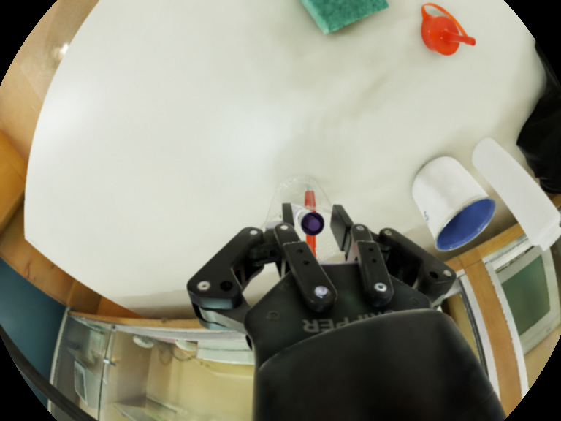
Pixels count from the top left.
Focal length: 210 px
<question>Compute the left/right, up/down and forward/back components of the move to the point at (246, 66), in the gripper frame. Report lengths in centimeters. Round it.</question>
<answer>Measured from the fingertips in the gripper frame, the point at (246, 66) lies 5 cm left, 13 cm up and 4 cm forward.</answer>
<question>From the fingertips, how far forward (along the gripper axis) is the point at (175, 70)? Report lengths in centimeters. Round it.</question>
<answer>About 4 cm.</answer>
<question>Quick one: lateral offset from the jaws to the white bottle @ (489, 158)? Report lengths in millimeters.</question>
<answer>Roughly 247 mm right for the white bottle @ (489, 158).</answer>
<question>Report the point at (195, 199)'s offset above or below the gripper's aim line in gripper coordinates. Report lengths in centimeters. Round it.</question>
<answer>For the arm to point straight at the point at (195, 199), its up/down shift in the end effector's frame is 3 cm down.</answer>
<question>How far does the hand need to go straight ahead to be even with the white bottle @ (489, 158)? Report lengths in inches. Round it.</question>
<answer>That'd be 1 in.</answer>
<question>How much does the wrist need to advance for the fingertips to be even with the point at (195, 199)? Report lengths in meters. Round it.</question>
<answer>0.10 m or so.</answer>
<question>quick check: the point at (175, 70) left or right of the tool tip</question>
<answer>My answer: left.</answer>
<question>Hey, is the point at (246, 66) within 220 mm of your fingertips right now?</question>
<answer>yes</answer>
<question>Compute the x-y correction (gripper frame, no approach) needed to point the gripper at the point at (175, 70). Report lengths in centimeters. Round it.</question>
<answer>The alignment correction needed for the point at (175, 70) in the end effector's frame is 12 cm left and 13 cm up.</answer>
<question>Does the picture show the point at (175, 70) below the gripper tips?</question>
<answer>No.</answer>
